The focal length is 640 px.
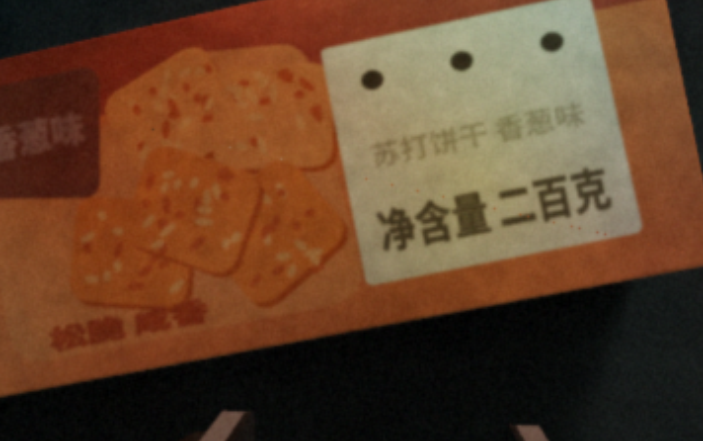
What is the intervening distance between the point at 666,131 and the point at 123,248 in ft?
0.477

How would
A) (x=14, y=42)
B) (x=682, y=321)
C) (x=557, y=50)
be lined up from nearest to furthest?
1. (x=557, y=50)
2. (x=682, y=321)
3. (x=14, y=42)

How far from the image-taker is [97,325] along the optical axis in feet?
0.564

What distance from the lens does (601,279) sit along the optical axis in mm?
163

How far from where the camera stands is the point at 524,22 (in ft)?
0.556

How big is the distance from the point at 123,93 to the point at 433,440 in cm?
14.7

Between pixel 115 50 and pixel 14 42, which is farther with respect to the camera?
pixel 14 42

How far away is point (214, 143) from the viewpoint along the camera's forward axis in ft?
0.568

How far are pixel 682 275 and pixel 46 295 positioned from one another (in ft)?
0.651

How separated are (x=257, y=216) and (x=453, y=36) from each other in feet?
0.230

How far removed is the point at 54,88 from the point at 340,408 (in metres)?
0.134

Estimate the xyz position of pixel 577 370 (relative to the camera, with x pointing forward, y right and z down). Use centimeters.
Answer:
(21.6, 7.7, 5.1)

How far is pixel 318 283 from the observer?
16.8cm

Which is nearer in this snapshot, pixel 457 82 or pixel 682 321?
pixel 457 82

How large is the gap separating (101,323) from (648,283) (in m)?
0.173

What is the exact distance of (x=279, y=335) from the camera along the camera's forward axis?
0.551ft

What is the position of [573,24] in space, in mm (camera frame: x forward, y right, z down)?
(168, 58, -51)

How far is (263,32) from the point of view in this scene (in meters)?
0.175

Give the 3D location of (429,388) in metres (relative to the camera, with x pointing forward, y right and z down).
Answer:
(0.219, 0.027, 0.058)

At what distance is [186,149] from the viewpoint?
174 mm

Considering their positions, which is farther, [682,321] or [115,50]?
[682,321]

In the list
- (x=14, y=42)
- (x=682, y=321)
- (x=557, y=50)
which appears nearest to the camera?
(x=557, y=50)

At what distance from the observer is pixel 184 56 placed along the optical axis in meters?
0.176
